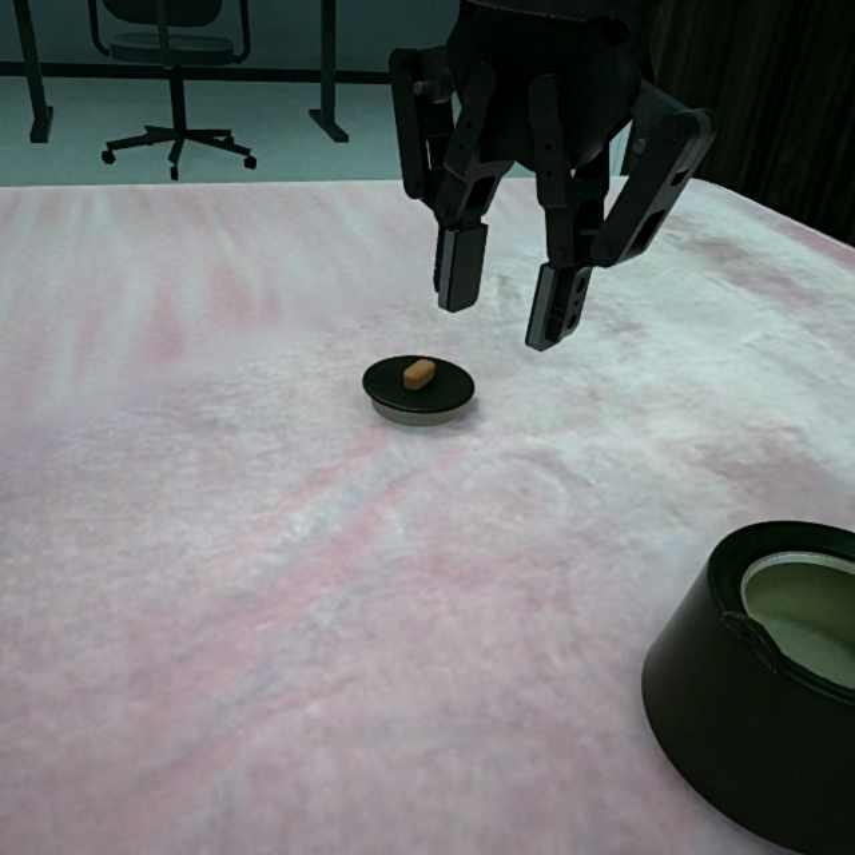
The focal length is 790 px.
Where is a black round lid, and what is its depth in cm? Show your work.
Location: (440, 402)
Endpoints: (365, 391), (474, 391)
Size in pixels = 474 − 365 = 109 px
Actual size ≈ 5.6 cm
Depth = focal length × actual size ÷ size in pixels = 790 × 5.6 ÷ 109 = 40.6 cm
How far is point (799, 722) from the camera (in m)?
0.208
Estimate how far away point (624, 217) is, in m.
0.282
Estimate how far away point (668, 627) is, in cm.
26.0
